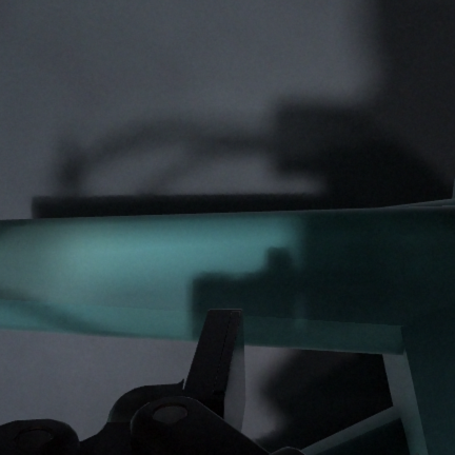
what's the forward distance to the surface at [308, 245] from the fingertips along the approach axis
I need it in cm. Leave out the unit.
9.6
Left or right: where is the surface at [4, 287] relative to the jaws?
left
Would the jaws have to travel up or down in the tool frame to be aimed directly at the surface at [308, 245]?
down
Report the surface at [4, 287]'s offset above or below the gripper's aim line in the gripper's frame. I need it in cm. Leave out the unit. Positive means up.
-2.4
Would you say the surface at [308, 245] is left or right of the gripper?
left
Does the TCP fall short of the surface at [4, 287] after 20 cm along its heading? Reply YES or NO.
NO
